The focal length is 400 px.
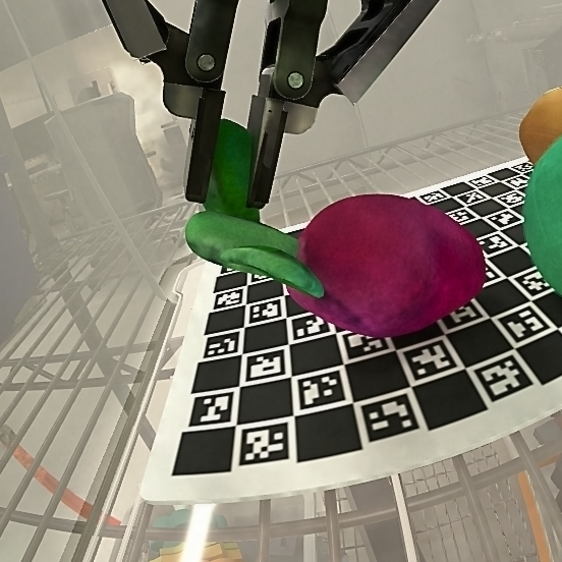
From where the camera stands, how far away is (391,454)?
0.11 metres

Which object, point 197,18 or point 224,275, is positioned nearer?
point 197,18

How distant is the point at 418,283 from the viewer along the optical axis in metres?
0.11

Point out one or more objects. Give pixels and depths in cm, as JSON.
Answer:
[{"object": "pink radish toy", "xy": [338, 257], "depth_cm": 11.6}]

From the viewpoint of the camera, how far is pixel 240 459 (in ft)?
0.39

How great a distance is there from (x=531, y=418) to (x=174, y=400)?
126 millimetres

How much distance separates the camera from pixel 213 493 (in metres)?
0.11

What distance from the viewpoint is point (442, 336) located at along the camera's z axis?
144 mm

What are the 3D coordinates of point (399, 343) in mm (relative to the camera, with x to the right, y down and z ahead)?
(46, 25, 148)

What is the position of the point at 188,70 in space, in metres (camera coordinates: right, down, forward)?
(-0.025, -0.060, 0.100)

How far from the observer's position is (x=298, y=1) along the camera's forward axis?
0.09m

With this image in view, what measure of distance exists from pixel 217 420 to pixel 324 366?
1.73 inches

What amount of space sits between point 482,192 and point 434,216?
0.14 m

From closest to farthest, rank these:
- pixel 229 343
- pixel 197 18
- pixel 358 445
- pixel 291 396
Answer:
1. pixel 197 18
2. pixel 358 445
3. pixel 291 396
4. pixel 229 343

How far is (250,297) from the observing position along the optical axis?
0.681 ft

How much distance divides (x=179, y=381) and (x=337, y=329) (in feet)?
0.23

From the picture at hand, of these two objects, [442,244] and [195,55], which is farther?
[442,244]

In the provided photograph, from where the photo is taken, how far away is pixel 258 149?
120 mm
